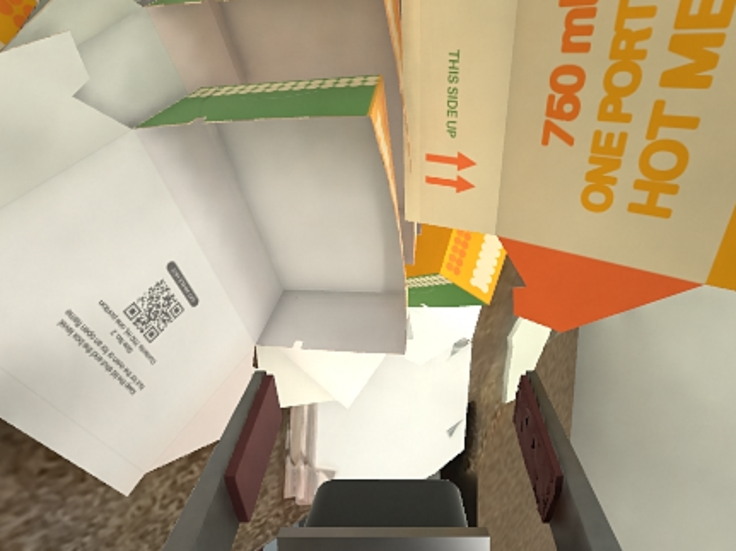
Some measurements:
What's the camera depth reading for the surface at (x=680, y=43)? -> 176 millimetres
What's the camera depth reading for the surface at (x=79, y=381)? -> 229 millimetres
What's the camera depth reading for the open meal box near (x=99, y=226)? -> 222 millimetres
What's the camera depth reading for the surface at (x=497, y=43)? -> 223 millimetres
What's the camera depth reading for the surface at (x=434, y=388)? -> 601 millimetres
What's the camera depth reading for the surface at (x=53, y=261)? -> 208 millimetres
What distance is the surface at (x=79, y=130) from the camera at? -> 201 millimetres
